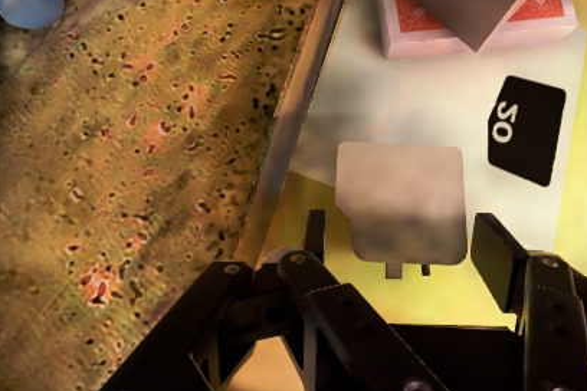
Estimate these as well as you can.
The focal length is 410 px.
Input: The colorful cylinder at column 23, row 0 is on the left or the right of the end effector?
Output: Left.
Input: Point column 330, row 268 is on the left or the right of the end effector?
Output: Left.
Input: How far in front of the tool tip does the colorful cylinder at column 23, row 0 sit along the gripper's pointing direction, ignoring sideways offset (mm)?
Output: 75 mm.
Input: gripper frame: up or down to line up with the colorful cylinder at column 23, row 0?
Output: Up.
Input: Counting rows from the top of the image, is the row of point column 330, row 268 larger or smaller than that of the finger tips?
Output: Larger.
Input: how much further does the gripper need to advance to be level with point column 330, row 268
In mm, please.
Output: 9 mm.
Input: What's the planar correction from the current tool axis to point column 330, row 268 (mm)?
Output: Left by 29 mm / down by 25 mm.
